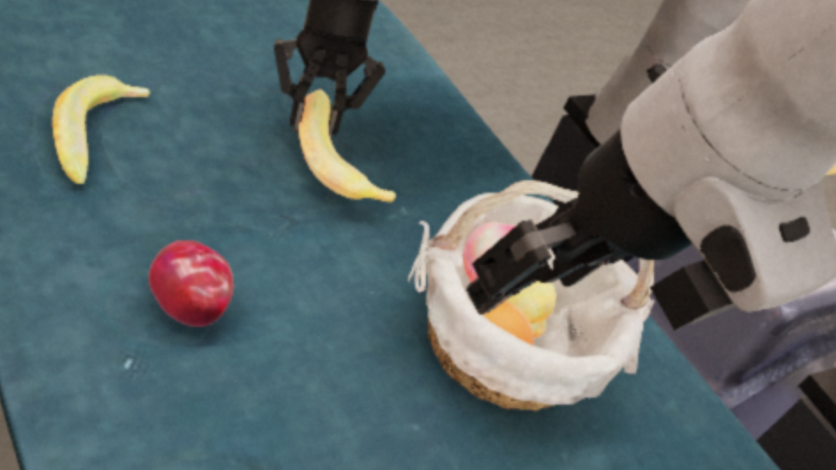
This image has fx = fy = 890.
> gripper aperture needed for the red apple at 177,276?
1) 0.04 m
2) 0.08 m
2) 0.08 m
> Camera distance of the yellow banana at 324,165?
1) 1.01 m
2) 1.76 m
1) 1.01 m
> How far off is the red apple at 177,276 from the yellow banana at 324,165?
1) 0.07 m
2) 0.25 m
3) 0.16 m
4) 0.10 m
2) 0.25 m
